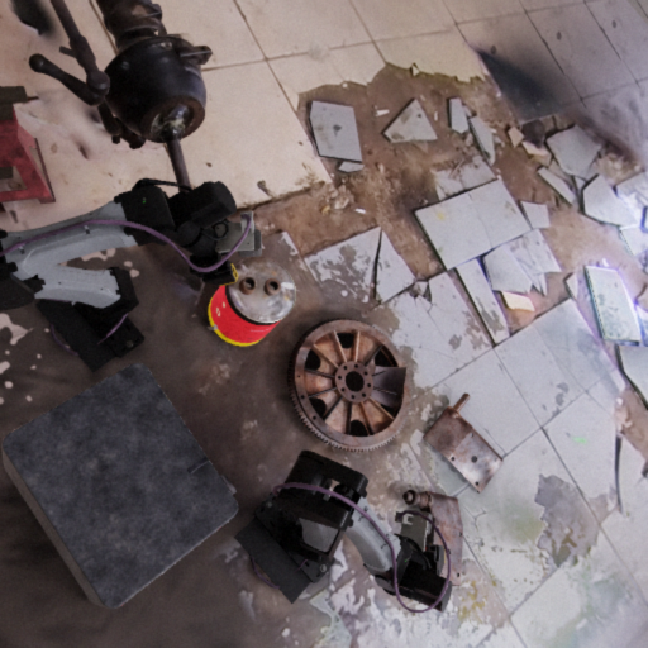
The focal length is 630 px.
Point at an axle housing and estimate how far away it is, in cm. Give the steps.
Position in the image: (155, 82)
Edge pixels: (100, 118), (172, 34)
Span in pixels = sqrt((172 - 100)^2 + (118 - 34)^2) = 111 px
Real span: about 20.4 cm
Distance from the camera = focal length * real span / span in pixels = 630 * 20.4 / 111 = 115.8 cm
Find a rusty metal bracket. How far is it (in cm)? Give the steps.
Position in the image: (446, 442)
Edge pixels: (441, 412), (498, 468)
Span in pixels = sqrt((498 - 441)^2 + (468 - 412)^2) = 80 px
Real span: about 20.0 cm
Distance from the camera = focal length * real span / span in pixels = 630 * 20.0 / 80 = 157.5 cm
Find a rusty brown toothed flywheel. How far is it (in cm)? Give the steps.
Position in the image: (323, 408)
Edge pixels: (301, 337), (398, 434)
Span in pixels = sqrt((398 - 301)^2 + (434 - 337)^2) = 137 px
Real span: about 31.9 cm
Distance from the camera = focal length * real span / span in pixels = 630 * 31.9 / 137 = 146.7 cm
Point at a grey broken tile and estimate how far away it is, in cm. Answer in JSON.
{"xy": [336, 130], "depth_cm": 176.7}
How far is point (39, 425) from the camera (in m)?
1.00
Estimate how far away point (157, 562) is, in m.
1.00
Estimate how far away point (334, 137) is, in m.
1.76
